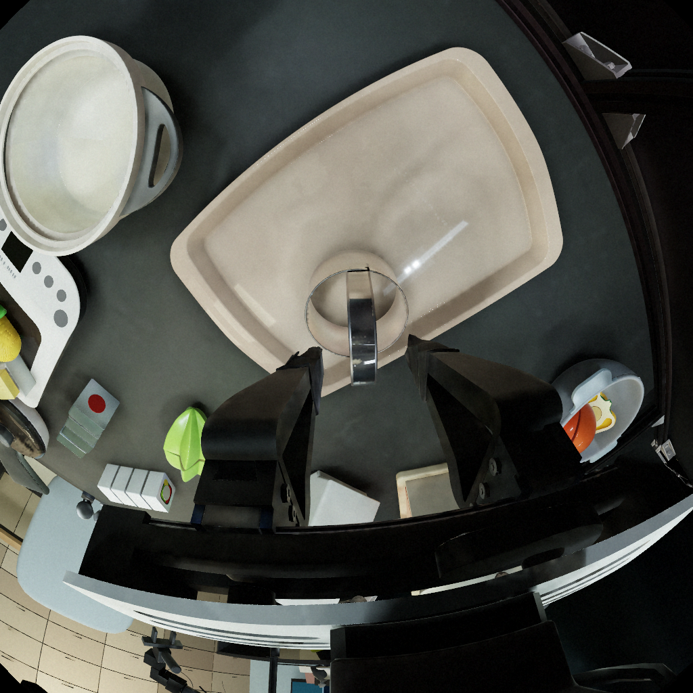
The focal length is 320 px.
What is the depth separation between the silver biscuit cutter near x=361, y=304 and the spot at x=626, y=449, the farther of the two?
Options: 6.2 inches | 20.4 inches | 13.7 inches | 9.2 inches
9.2 inches
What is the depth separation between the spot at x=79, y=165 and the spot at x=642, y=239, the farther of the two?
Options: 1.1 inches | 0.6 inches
1.1 inches
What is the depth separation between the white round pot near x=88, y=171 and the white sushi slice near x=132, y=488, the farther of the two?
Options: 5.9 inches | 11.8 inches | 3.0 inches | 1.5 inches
5.9 inches
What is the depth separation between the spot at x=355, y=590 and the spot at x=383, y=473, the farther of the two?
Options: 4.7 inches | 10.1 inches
10.1 inches
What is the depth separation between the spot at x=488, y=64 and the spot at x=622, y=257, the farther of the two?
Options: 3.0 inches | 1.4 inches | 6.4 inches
3.0 inches
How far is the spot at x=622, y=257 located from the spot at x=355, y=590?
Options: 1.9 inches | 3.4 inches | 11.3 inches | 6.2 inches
11.3 inches
